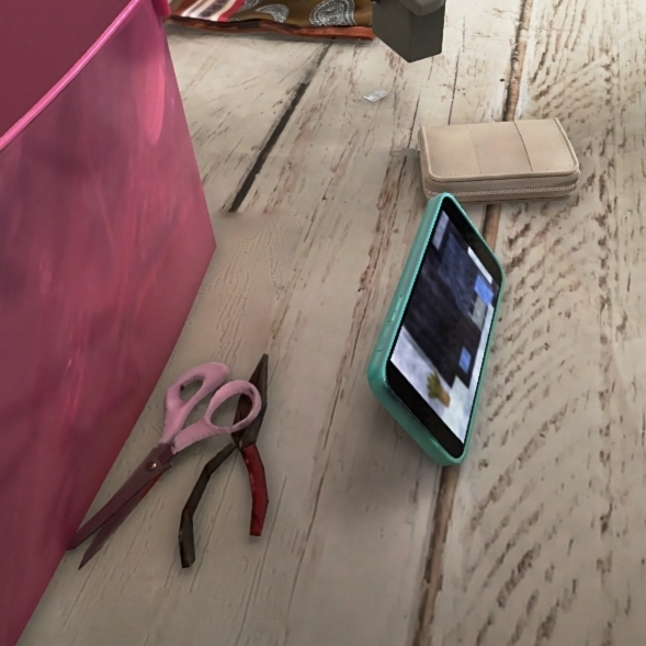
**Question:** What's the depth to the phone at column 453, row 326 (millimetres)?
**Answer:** around 397 mm

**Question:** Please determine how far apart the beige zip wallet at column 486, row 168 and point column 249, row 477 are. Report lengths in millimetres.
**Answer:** around 297 mm

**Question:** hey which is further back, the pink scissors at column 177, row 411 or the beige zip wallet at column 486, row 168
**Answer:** the beige zip wallet

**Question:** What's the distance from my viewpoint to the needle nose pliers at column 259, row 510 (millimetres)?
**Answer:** around 355 mm

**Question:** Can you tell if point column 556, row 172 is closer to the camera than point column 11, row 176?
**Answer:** no

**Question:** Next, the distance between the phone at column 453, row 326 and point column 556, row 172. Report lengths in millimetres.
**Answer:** around 186 mm

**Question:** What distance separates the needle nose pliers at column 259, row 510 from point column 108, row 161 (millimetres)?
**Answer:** around 195 mm

